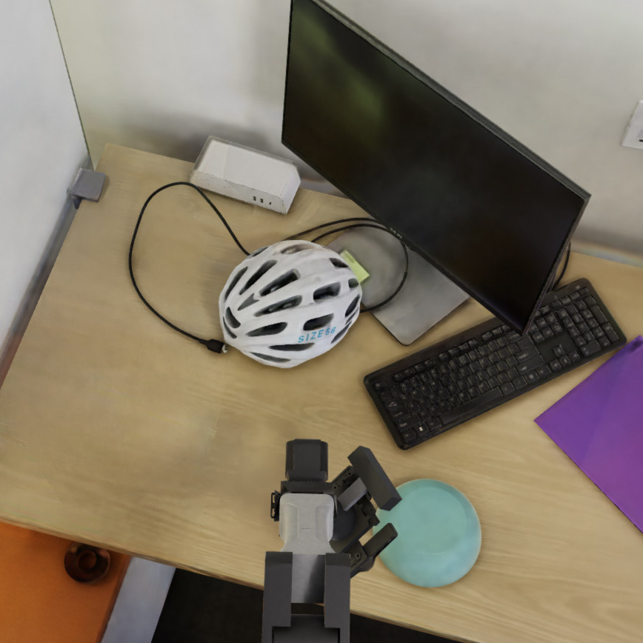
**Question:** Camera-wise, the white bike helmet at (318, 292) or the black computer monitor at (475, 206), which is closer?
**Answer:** black computer monitor

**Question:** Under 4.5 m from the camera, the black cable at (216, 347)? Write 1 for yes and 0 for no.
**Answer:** 1

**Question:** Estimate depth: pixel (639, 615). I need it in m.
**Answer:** 1.66

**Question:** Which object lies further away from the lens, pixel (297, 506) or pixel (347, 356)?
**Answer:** pixel (347, 356)

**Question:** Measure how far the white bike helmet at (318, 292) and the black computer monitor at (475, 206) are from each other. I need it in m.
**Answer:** 0.35

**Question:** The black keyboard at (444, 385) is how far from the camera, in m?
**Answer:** 1.80

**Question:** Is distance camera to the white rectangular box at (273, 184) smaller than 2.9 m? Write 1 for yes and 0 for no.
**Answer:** 1

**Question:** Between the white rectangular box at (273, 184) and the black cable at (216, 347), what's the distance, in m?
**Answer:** 0.32

